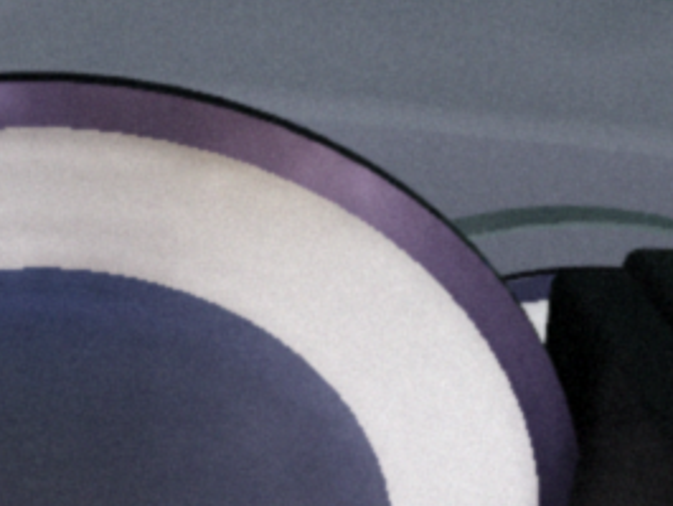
Input: What's the camera's distance to point (318, 321)? Report lengths in centimetres. Just the number.
Output: 6.7
Input: What is the Euclidean distance between point (283, 497) and point (62, 92)? Report lengths in centimetres. Just the number.
Output: 2.0
Input: What depth would a depth sensor at the camera report for point (219, 263)? Report lengths in centimetres. Just the number.
Output: 6.5
Input: How far is point (62, 92) from where the picture was taken? Report lengths in centimetres. Just the number.
Output: 6.1
